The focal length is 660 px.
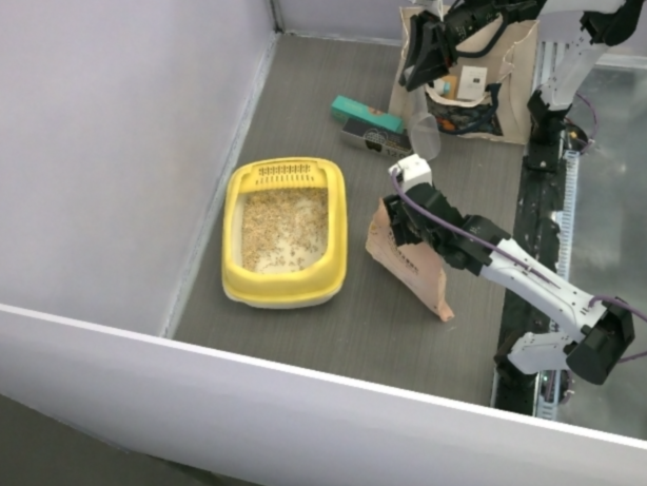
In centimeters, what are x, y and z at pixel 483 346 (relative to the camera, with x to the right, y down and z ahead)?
(34.1, 22.1, 141.2)

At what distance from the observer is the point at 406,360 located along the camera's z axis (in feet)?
4.650

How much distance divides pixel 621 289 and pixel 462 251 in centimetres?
60.3

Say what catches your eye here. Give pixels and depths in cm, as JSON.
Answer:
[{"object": "teal box", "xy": [344, 104], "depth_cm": 168.9}, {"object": "black box", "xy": [365, 131], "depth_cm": 164.6}, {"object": "clear plastic scoop", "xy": [424, 137], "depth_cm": 133.2}]

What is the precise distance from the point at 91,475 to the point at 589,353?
175.1 cm

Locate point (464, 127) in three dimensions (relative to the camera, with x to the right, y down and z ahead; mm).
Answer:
(347, -286, 1631)

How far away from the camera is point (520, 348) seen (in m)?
1.202

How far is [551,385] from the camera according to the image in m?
1.354

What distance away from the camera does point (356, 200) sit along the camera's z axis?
1.612 metres

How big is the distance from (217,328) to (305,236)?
29.8 centimetres

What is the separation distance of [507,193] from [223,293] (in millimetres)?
711

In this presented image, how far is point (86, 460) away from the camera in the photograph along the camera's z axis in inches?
85.22

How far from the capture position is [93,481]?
2.131 meters

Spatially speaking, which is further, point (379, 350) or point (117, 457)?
point (117, 457)

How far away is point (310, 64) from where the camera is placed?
1.827 m

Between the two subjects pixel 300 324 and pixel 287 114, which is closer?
pixel 300 324

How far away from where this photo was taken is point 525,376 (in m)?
1.238

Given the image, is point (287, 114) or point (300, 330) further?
point (287, 114)
